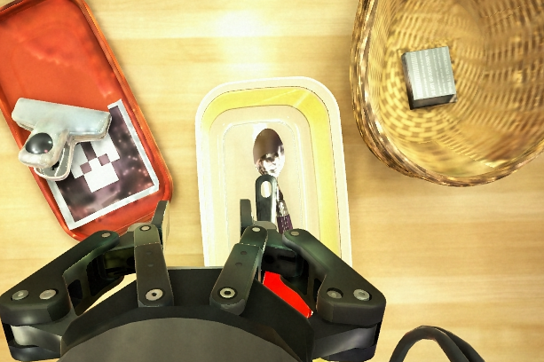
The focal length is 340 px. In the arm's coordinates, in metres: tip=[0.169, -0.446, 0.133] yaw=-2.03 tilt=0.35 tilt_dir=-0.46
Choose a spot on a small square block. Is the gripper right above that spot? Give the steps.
Small square block: at (421, 83)
Where the gripper would land: (210, 204)
Offset right in the picture ≈ 0.186 m
Offset up in the picture ≈ 0.107 m
Picture right, in the arm's axes = (cos(yaw), sin(yaw)) = (cos(-2.03), sin(-2.03)) = (-0.443, -0.896)
Picture up, in the arm's axes = (-sin(yaw), cos(yaw)) = (0.896, -0.443)
Move = offset right · picture right + offset up · picture up = 0.186 · (-0.443, -0.896) + 0.107 · (0.896, -0.443) = (0.013, -0.214) m
New position = tip + move = (0.169, -0.446) + (0.013, -0.214) = (0.182, -0.660) m
Distance to move = √(0.013² + (-0.214)²) = 0.214 m
Lined up (within 0.02 m)? 0.214 ≥ 0.02, so no
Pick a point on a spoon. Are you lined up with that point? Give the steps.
Spoon: at (272, 161)
Where the gripper would land: (210, 204)
Offset right in the picture ≈ 0.059 m
Offset up in the picture ≈ 0.039 m
Picture right, in the arm's axes = (cos(yaw), sin(yaw)) = (cos(-2.03), sin(-2.03)) = (-0.443, -0.896)
Picture up, in the arm's axes = (-sin(yaw), cos(yaw)) = (0.896, -0.443)
Move = offset right · picture right + offset up · picture up = 0.059 · (-0.443, -0.896) + 0.039 · (0.896, -0.443) = (0.009, -0.070) m
New position = tip + move = (0.169, -0.446) + (0.009, -0.070) = (0.178, -0.516) m
Distance to move = √(0.009² + (-0.070)²) = 0.071 m
Lined up (within 0.02 m)? 0.071 ≥ 0.02, so no
